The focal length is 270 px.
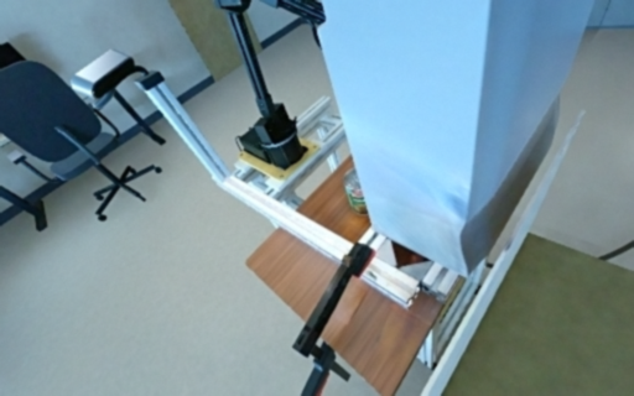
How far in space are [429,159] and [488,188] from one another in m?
0.089

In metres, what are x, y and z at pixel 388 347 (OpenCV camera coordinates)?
(0.107, 0.224, 0.403)

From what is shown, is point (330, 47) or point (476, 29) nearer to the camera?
point (476, 29)

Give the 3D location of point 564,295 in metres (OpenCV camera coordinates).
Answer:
(0.463, 0.182, 0.505)

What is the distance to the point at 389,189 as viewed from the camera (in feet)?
1.185

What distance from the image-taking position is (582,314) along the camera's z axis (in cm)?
47.8

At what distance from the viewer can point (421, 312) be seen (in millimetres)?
421

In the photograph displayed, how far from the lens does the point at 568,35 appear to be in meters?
0.303

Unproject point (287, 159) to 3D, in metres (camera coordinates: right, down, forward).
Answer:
(-0.070, -0.094, 0.648)

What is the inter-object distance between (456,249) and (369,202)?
0.136 meters

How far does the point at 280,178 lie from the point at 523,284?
21.86 inches

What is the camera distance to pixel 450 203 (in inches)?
11.79

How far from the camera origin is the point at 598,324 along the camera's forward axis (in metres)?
0.463

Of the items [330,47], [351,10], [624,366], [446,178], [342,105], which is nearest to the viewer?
[351,10]

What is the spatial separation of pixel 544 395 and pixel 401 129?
497mm

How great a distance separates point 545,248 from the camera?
1.860ft

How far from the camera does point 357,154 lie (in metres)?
0.351

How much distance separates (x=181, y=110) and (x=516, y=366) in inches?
32.23

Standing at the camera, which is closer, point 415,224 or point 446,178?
point 446,178

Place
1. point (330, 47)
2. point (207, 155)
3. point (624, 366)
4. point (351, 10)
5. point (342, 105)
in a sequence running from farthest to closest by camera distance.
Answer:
point (207, 155)
point (624, 366)
point (342, 105)
point (330, 47)
point (351, 10)

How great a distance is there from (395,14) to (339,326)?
425 mm

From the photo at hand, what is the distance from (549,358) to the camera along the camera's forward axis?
0.454 m

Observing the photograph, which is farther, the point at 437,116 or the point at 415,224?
the point at 415,224
